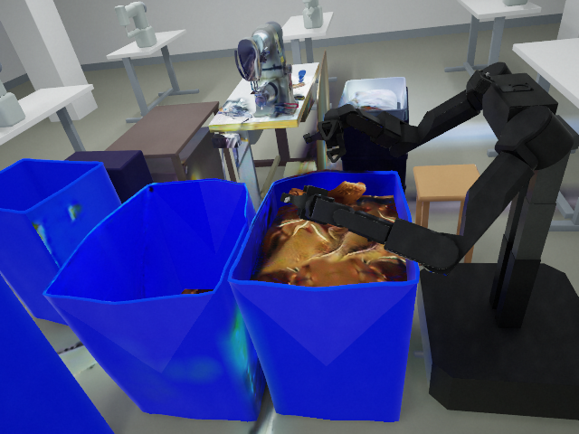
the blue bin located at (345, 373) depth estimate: 1.38m
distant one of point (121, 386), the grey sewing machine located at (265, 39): The grey sewing machine located at (265, 39)
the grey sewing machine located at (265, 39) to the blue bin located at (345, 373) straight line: 1.55m
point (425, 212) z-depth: 2.02m
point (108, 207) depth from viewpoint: 2.05m
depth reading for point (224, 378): 1.45m
